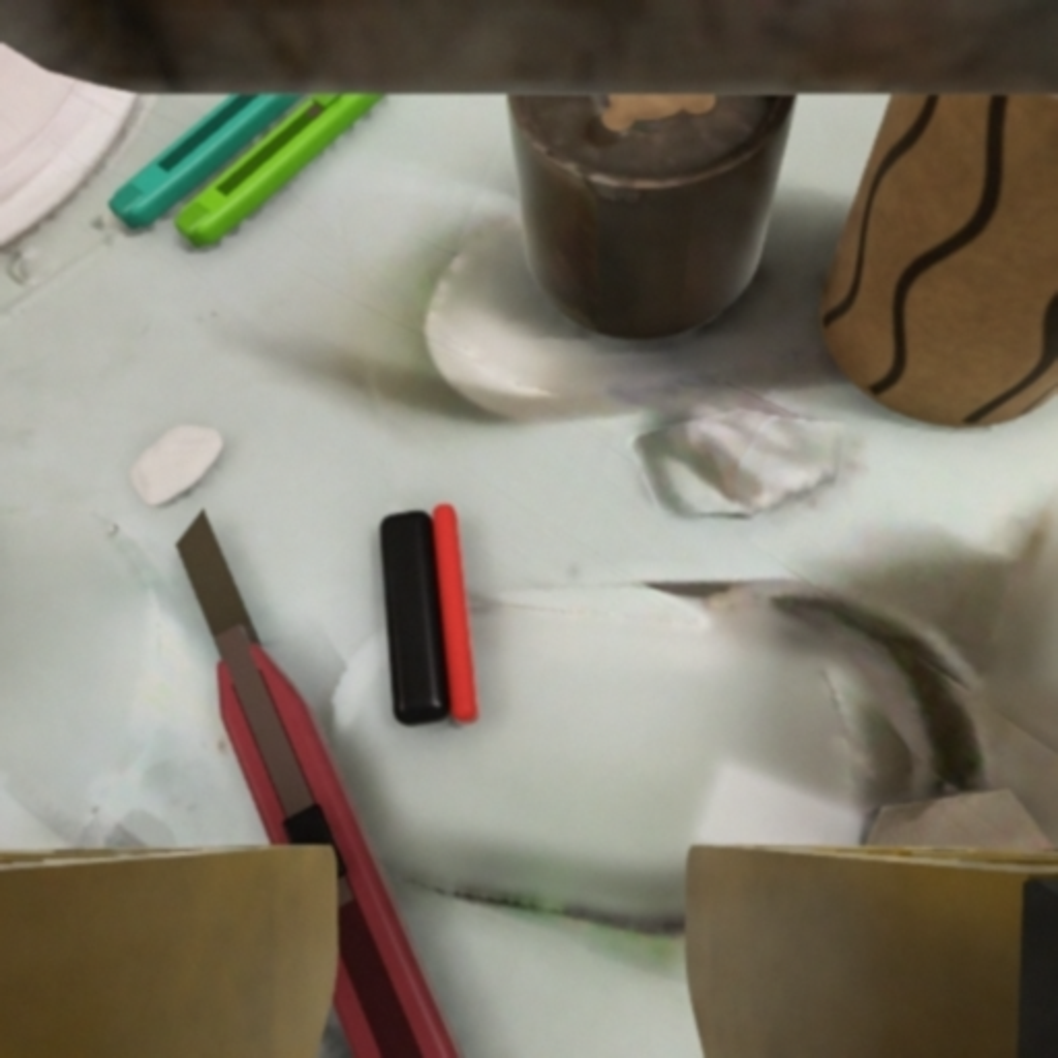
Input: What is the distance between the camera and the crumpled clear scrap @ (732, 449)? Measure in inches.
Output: Somewhere near 9.0 in.
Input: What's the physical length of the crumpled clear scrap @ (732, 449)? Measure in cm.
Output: around 5.0 cm
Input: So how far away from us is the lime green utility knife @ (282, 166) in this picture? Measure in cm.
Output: About 27.7 cm from the camera.
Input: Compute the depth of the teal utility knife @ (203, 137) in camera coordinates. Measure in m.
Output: Roughly 0.282 m.
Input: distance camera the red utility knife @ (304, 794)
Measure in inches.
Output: Estimated at 8.0 in.
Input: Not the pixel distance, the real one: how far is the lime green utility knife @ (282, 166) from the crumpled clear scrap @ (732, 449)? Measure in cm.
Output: Around 16.2 cm, point to point.
